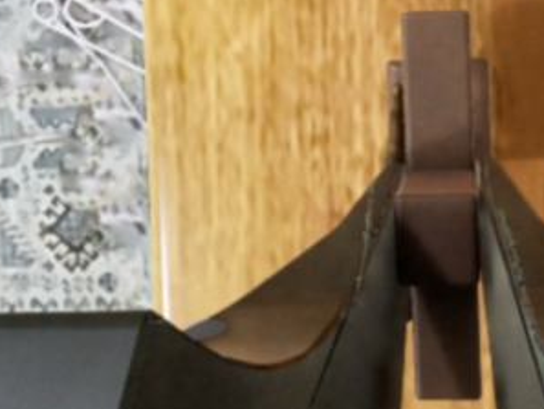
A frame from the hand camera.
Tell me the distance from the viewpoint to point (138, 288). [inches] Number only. 53.6
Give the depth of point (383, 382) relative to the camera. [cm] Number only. 11.3
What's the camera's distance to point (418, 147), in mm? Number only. 145
